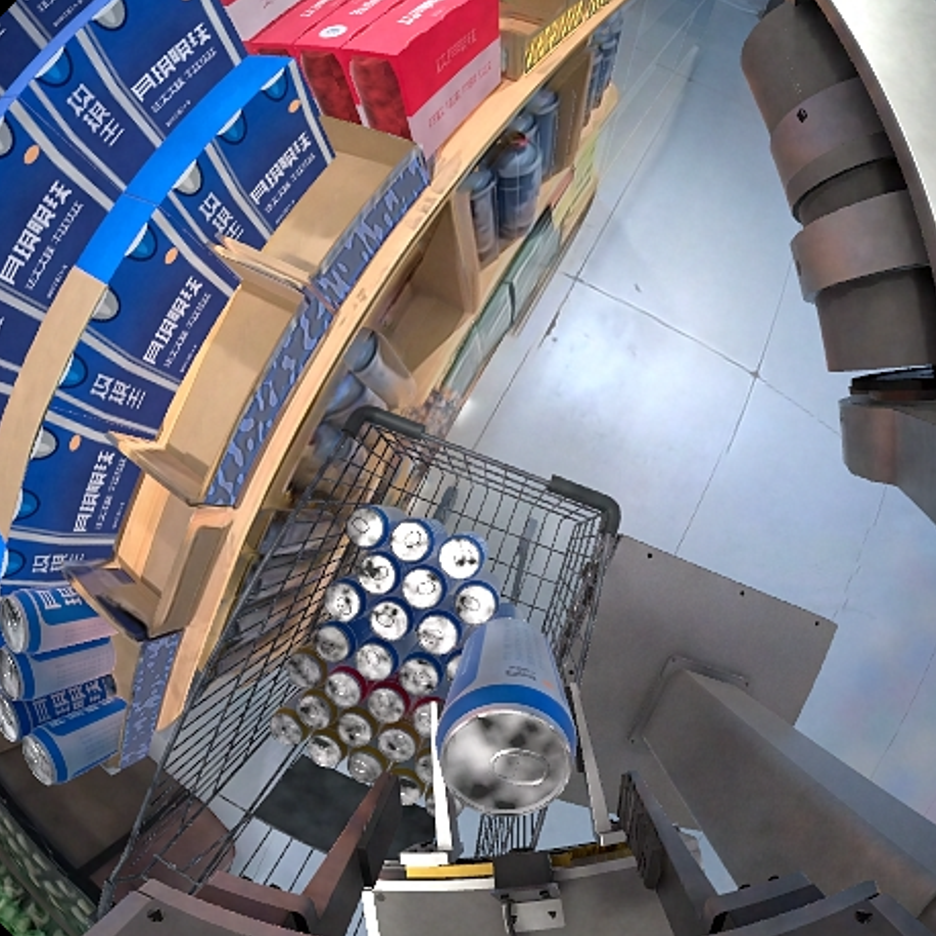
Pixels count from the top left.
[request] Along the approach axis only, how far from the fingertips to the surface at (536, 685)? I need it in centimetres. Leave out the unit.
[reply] 4.5
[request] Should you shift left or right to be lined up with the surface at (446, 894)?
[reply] left
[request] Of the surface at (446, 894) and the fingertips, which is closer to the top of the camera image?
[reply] The fingertips
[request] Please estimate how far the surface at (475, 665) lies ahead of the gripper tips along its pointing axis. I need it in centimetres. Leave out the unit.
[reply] 7.7
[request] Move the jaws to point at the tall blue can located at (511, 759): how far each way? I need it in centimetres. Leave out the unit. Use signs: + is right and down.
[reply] [0.1, -0.6]
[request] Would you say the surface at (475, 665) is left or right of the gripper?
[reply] left
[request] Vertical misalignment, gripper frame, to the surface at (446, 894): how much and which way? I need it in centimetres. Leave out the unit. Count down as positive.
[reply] 7.4
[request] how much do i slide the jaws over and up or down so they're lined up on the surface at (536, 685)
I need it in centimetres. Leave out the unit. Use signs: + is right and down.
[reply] [1.2, -3.2]
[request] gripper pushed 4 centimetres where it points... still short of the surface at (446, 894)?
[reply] No
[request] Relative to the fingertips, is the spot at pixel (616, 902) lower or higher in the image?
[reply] Lower
